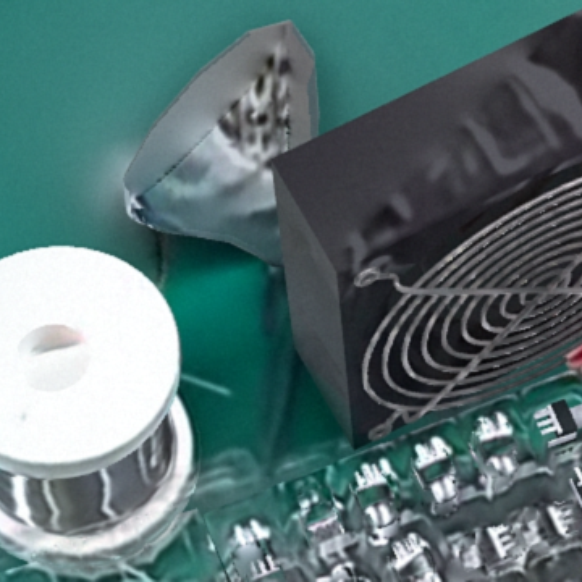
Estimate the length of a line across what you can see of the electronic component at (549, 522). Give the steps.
Actual size ≈ 1.1 cm
Opposite edges: (543, 506), (557, 542)
Size in pixels = sqrt((557 - 543)^2 + (542 - 506)^2) = 39 px
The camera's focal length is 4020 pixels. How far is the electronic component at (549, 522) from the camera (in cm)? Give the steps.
Distance from the camera = focal length * actual size / size in pixels = 4020 * 1.1 / 39 = 113.4 cm
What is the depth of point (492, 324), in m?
1.174
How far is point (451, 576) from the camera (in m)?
1.136
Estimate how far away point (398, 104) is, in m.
1.076
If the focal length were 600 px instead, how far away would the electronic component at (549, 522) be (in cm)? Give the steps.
Distance from the camera = focal length * actual size / size in pixels = 600 * 1.1 / 39 = 16.9 cm
